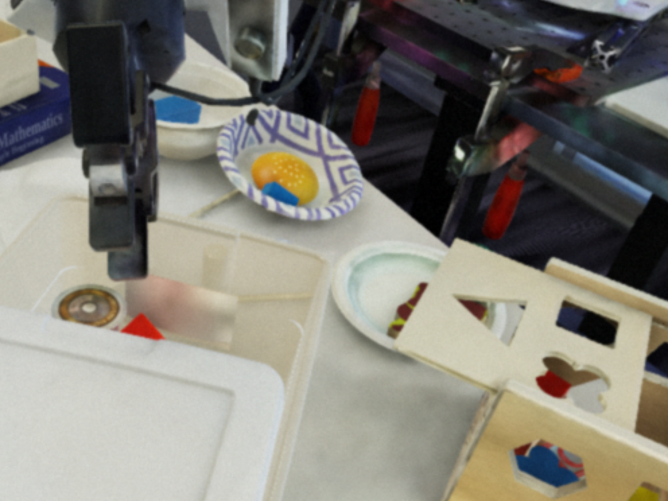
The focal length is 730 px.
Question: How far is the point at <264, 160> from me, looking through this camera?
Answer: 72.9 cm

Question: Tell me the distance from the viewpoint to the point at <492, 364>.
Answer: 41.3 cm

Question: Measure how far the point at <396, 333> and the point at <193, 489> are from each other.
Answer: 30.4 cm

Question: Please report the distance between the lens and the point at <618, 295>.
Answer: 47.9 cm

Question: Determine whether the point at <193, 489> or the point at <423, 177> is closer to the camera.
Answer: the point at <193, 489>

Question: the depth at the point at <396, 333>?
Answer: 59.4 cm

